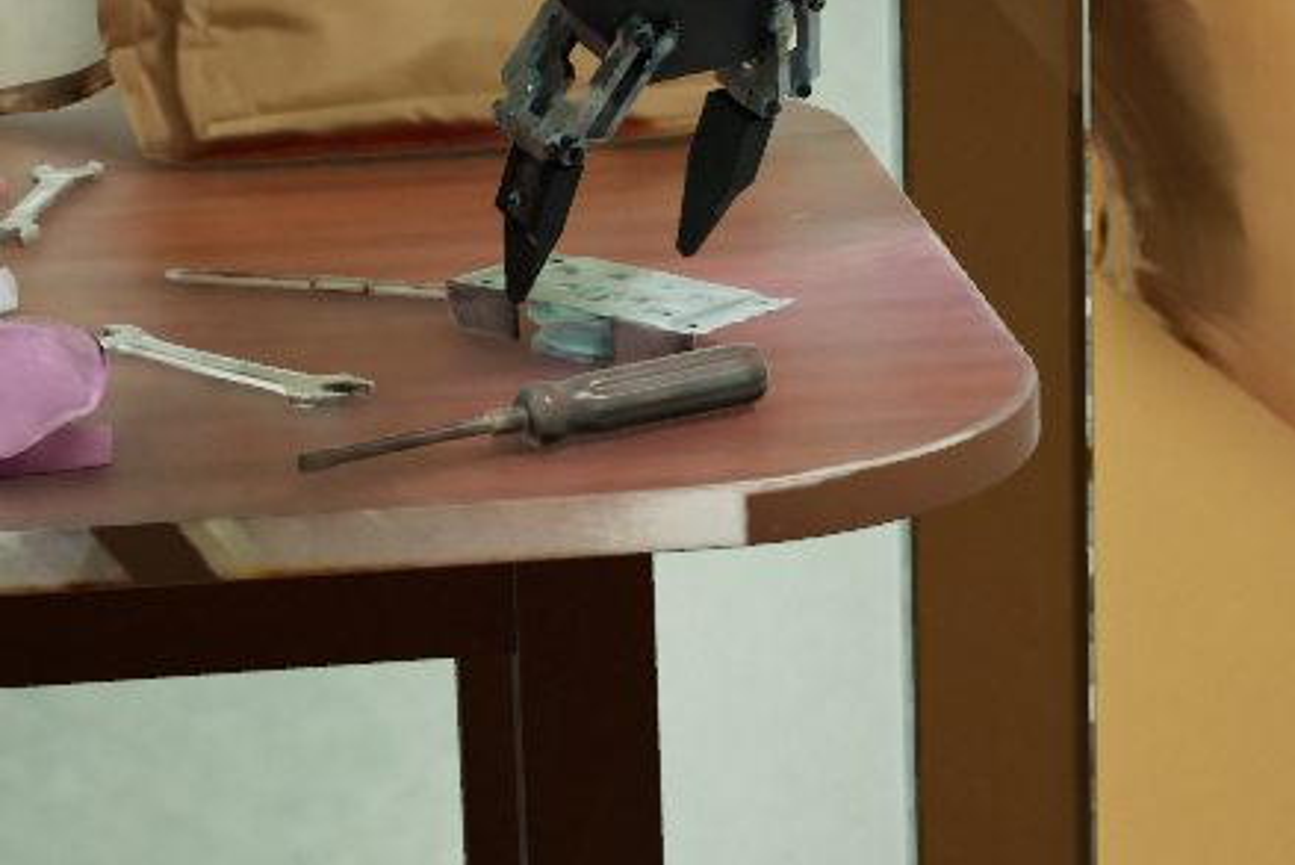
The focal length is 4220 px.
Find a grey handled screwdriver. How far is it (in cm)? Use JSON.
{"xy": [694, 394], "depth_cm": 128.6}
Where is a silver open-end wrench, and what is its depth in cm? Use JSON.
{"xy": [122, 343], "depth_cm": 138.7}
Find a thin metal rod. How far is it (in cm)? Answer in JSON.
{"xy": [249, 276], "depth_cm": 147.5}
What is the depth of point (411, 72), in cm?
165.4
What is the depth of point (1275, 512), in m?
1.931
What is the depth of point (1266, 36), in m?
1.880
